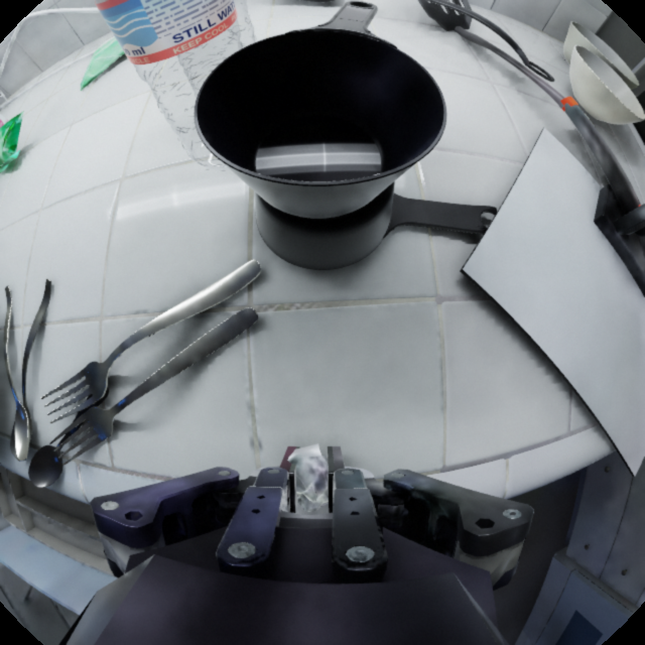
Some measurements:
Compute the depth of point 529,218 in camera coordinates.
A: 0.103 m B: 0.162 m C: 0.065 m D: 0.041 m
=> B
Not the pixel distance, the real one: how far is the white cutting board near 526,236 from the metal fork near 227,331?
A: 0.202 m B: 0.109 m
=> A
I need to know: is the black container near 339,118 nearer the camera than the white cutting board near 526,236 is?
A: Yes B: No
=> A
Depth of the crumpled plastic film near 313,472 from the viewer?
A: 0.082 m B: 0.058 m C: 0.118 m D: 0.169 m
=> C
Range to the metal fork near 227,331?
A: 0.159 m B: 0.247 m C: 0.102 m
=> A
